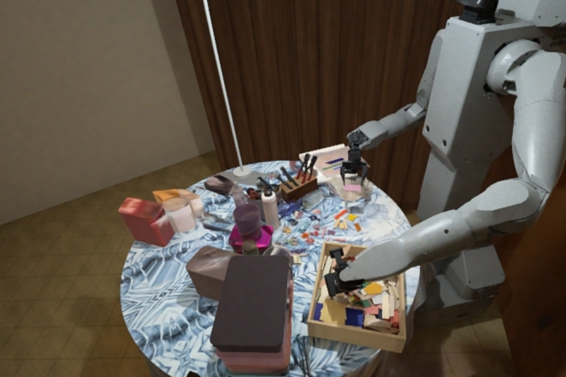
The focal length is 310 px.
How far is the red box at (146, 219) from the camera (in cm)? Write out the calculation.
Physical size ~ 24.2 cm
Endpoints: (134, 198), (163, 247)
Size in the image = sqrt((163 - 134)**2 + (247 - 198)**2) = 57 px
Distance = focal length * physical size / size in the image = 310 * 24.2 / 57 = 131.6 cm
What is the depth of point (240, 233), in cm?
119.7
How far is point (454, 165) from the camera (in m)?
1.201
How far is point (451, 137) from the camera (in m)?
1.114
